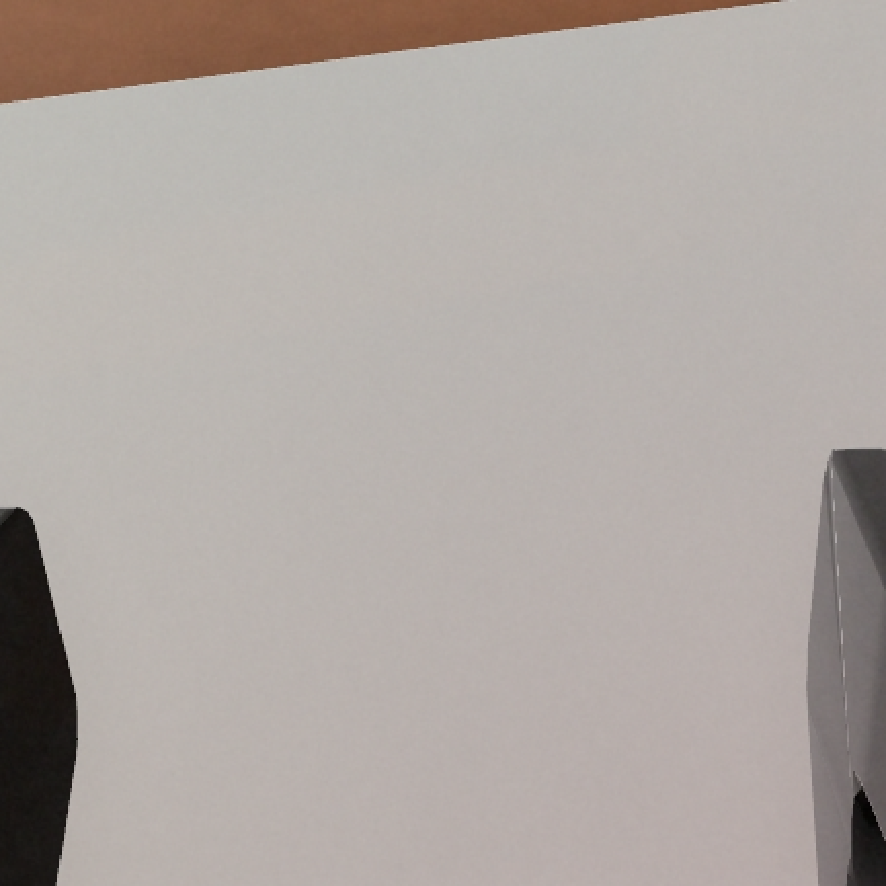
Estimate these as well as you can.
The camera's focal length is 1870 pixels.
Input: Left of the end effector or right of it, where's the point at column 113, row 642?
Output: left
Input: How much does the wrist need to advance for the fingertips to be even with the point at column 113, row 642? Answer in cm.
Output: about 6.5 cm
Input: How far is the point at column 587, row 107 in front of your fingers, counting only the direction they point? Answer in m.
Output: about 0.105 m
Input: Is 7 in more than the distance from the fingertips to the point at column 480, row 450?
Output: yes
